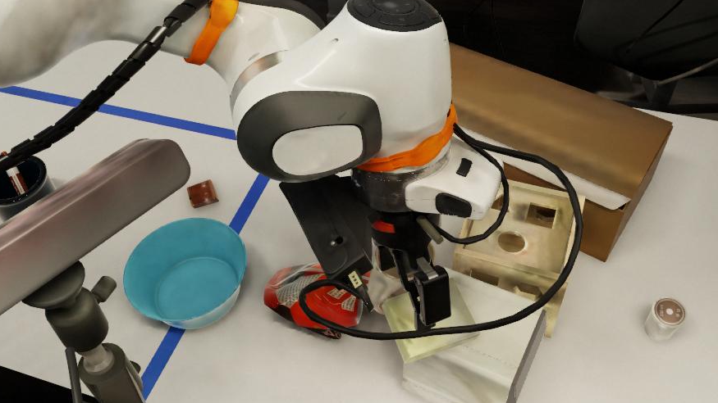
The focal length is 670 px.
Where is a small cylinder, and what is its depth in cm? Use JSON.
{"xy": [670, 314], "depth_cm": 86.8}
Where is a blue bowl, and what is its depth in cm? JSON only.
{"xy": [172, 272], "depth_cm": 101.9}
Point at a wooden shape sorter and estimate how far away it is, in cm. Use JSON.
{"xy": [550, 242], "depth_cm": 84.8}
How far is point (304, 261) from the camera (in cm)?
101.9
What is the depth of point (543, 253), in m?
0.838
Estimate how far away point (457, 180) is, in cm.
56.6
